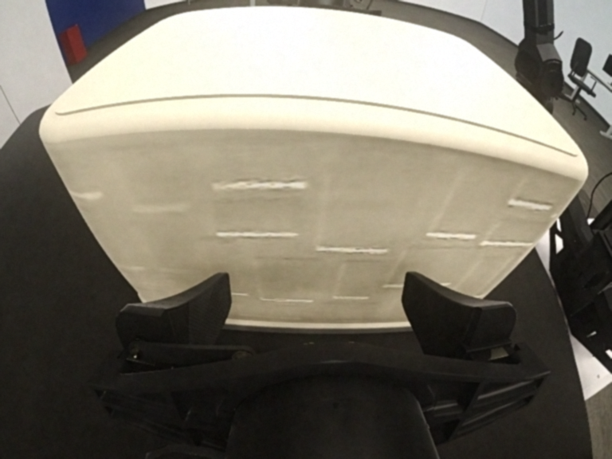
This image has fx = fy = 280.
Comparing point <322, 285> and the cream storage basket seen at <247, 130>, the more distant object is point <322, 285>.
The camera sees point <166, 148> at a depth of 3.7 inches.
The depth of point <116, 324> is 3.3 inches.
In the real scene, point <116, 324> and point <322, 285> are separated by 4.8 inches, point to point.
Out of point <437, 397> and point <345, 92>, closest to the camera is point <437, 397>.
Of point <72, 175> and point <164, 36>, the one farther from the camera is point <164, 36>.
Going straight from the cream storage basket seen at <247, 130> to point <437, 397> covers 4.2 inches.
